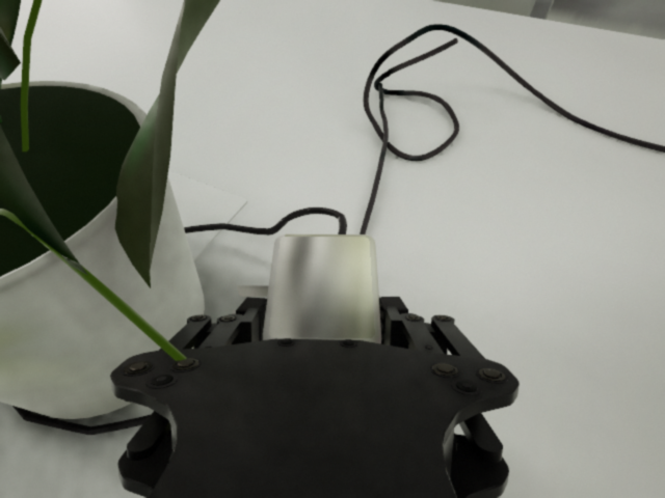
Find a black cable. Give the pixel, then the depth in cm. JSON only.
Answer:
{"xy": [341, 222], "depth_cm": 20.9}

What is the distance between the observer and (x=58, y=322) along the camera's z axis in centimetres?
13.5

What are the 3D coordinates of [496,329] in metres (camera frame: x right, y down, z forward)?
(0.103, 0.051, 0.241)

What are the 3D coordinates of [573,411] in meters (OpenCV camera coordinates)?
(0.132, 0.089, 0.210)

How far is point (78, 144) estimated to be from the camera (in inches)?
6.09

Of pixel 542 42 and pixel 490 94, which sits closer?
pixel 490 94

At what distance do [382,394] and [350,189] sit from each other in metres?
0.26

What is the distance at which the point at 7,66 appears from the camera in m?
0.11

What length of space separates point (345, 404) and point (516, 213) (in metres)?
0.28

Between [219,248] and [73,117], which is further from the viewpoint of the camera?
[219,248]

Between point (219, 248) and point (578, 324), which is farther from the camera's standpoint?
point (219, 248)

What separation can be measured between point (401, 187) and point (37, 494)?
29.9 cm

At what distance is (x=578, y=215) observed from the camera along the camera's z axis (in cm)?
30.4

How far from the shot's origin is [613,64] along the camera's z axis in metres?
0.46

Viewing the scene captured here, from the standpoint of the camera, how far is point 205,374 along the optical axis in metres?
0.08

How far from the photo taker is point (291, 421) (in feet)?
0.22

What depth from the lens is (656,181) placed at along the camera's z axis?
1.083ft
